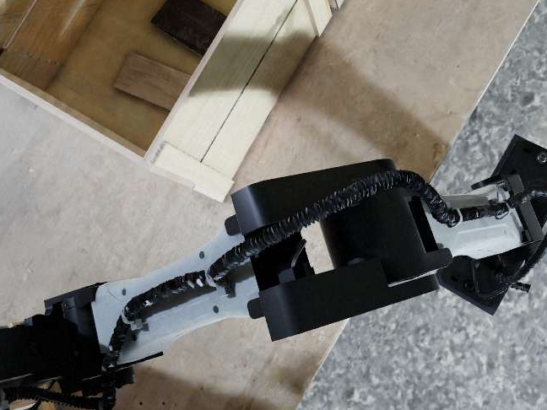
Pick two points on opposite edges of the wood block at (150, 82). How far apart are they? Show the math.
Physical size ≈ 5.8 cm
Edges: (144, 100), (159, 63)
Apparent size = sqrt((159 - 144)^2 + (100 - 63)^2) = 40 px
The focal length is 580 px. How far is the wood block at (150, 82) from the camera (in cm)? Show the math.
Distance from the camera = focal length * physical size / apparent size = 580 * 5.8 / 40 = 84.1 cm
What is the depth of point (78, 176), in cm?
84.7
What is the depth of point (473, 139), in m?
1.486
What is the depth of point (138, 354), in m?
0.443
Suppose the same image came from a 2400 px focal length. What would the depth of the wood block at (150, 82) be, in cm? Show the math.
Distance from the camera = focal length * physical size / apparent size = 2400 * 5.8 / 40 = 348.0 cm
